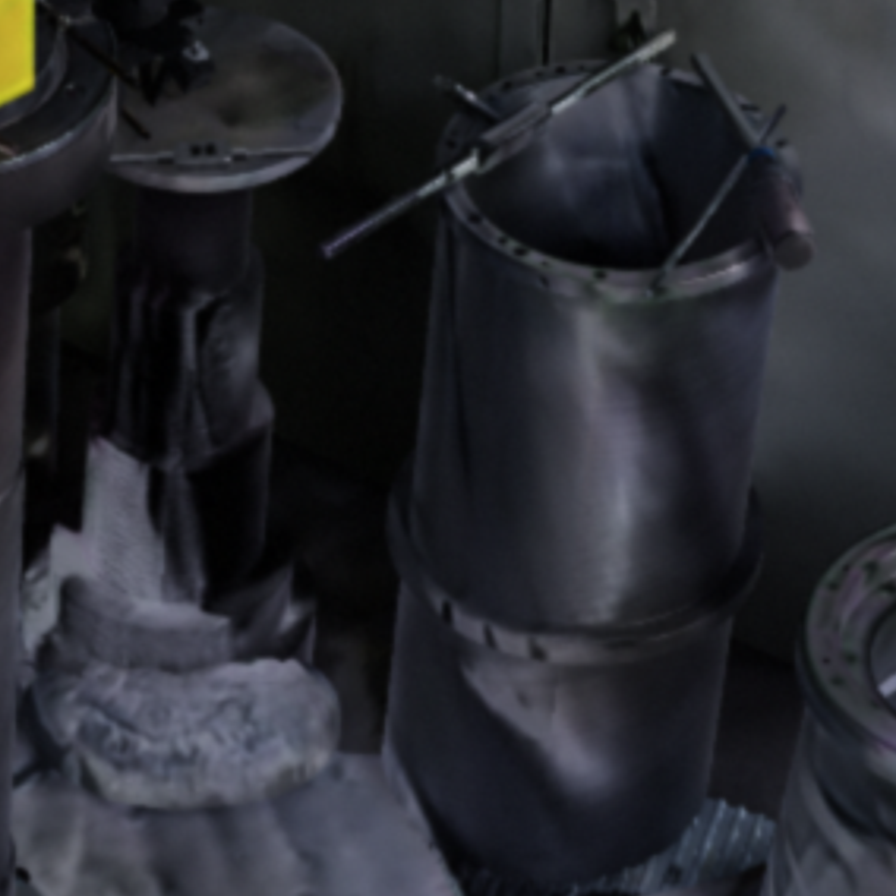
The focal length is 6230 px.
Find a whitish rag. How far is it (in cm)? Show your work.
Pixel: (137, 730)
Opposite edges: (162, 807), (180, 675)
Apparent size = √((180 - 162)² + (807 - 675)²) = 133 px
Physical size ≈ 11.4 cm
Distance = focal length · physical size / apparent size = 6230 · 11.4 / 133 = 534.0 cm
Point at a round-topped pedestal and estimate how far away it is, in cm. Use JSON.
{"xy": [153, 525], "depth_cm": 524.8}
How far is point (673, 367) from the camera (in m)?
4.913
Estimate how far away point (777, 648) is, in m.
5.462
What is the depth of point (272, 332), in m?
5.603
